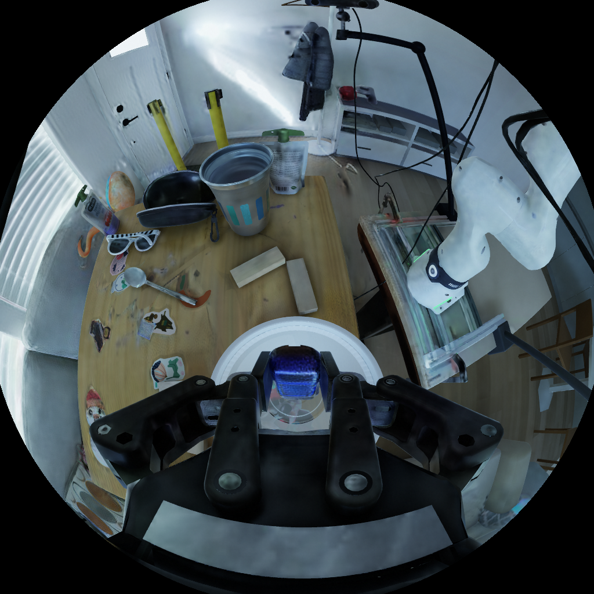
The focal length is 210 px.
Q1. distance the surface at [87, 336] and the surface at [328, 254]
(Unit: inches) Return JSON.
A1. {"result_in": 18.3}

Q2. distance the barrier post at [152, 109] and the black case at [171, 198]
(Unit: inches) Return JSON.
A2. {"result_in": 47.6}

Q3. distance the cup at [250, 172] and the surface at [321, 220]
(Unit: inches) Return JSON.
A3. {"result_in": 5.5}

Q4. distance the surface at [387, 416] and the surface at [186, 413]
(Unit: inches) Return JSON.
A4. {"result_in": 3.5}

